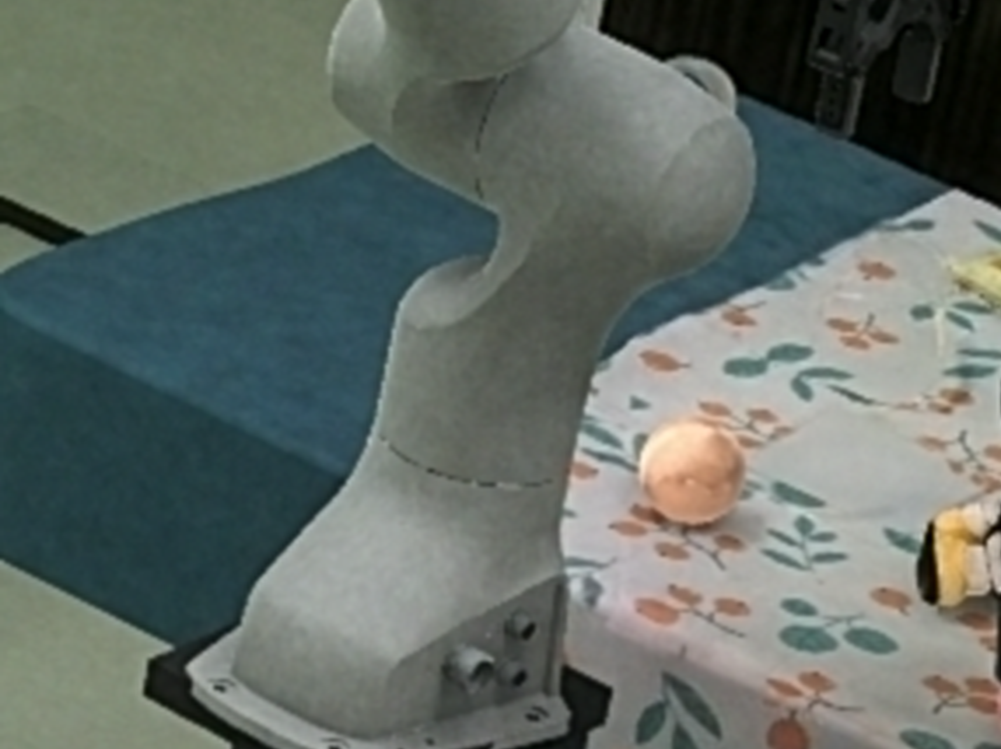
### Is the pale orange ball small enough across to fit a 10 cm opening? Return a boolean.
true

